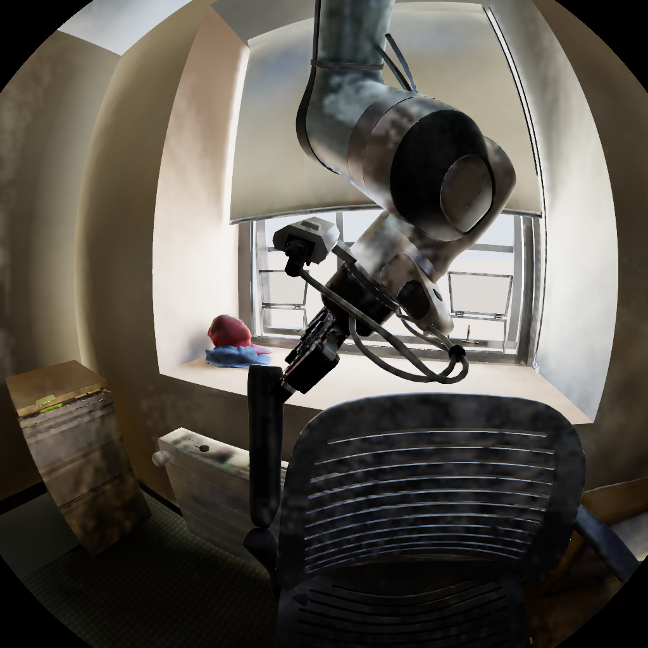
Question: depth of the red cap near (238, 332)
A rough figure will do. Reply in plain English.
Answer: I'd say 0.94 meters.

Question: I want to know how far the spot at (339, 57) is from the blue cap near (214, 355). A rough figure will do. Reply in plain English.
Answer: Best guess: 0.89 meters.

Question: Estimate the camera's range to the spot at (124, 247). A rough figure will do. Reply in plain English.
Answer: Its depth is about 0.80 meters.

Question: Determine the distance from the red cap near (238, 332) to the black office chair near (385, 411). A rough figure will do. Reply in plain English.
Answer: Straight line: 0.69 meters.

